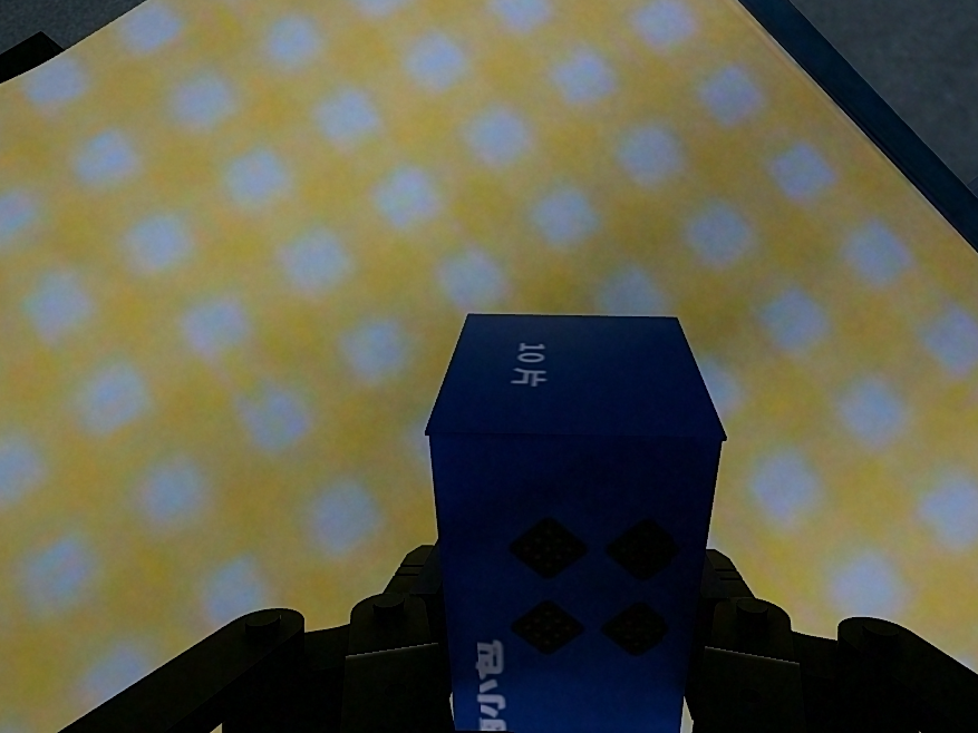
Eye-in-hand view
the spot at pixel [272, 567] left/right from fingers: left 5.2 in
the spot at pixel [379, 453] left/right from fingers: left 3.4 in
the spot at pixel [37, 645] left/right from fingers: left 9.1 in
